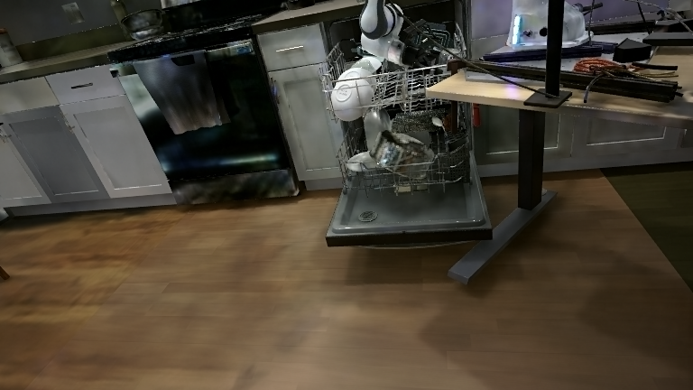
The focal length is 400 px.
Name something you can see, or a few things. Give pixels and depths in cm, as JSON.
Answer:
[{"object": "cookware", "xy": [146, 23], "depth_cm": 228.0}, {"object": "oven", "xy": [214, 85], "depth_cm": 186.6}, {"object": "dishwasher rack", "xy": [420, 182], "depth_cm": 162.2}]

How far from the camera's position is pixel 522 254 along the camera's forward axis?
1512 mm

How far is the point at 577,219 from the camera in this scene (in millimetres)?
1622

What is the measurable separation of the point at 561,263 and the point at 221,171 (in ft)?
5.503

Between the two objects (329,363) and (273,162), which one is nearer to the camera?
(329,363)

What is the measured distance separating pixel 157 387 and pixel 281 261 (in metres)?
0.659

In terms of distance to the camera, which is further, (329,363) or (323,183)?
(323,183)

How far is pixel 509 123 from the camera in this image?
1.797m

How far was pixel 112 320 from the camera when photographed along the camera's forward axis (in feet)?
5.372

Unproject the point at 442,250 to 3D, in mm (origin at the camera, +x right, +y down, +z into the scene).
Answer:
(391, 226, 1618)

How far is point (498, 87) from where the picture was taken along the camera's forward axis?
1.022 metres

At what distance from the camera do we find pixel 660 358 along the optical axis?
3.510ft

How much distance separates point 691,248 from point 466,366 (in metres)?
0.930

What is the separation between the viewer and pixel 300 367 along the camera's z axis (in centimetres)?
126.3

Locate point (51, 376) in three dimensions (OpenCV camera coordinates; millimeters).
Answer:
(-1063, 653, 1435)

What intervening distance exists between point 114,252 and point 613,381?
2.211 metres

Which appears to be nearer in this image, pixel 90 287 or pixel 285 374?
pixel 285 374

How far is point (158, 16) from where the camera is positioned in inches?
91.68
